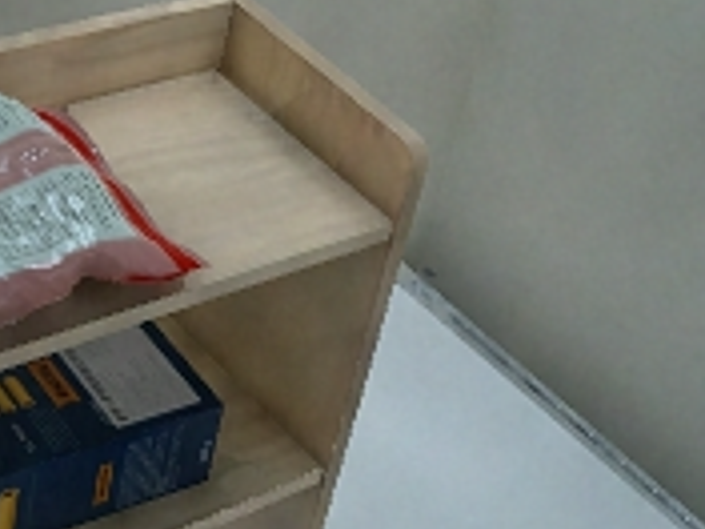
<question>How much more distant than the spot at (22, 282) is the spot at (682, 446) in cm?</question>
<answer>Around 70.3 cm</answer>
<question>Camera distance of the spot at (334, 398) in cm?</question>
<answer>Around 123.6 cm</answer>
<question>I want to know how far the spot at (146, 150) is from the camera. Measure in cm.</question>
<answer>Around 114.1 cm</answer>
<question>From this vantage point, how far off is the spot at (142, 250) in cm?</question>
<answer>Around 100.6 cm</answer>
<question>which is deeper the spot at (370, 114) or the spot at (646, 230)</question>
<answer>The spot at (646, 230)</answer>
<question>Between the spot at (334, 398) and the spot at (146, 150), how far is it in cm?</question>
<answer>Around 22.3 cm</answer>
